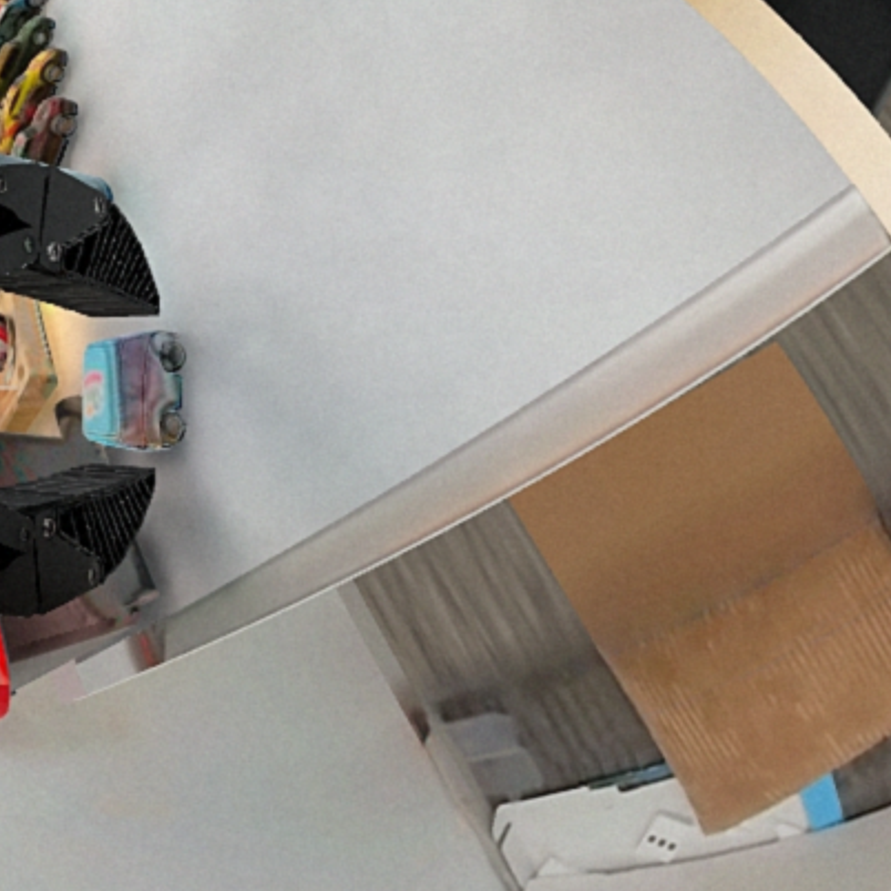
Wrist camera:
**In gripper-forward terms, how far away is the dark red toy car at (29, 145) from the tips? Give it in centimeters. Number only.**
5.3

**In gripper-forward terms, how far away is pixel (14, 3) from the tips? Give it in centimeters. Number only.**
9.3

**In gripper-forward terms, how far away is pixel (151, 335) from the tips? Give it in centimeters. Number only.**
0.6

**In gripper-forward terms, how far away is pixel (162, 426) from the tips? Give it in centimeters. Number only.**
0.7

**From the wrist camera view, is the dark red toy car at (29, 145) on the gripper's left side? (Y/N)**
Y

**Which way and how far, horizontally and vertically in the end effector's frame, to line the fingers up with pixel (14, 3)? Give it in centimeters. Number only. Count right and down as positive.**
(-16.2, -26.1)

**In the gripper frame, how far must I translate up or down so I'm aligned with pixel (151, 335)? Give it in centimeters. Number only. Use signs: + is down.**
-1.9

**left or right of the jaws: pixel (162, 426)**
right

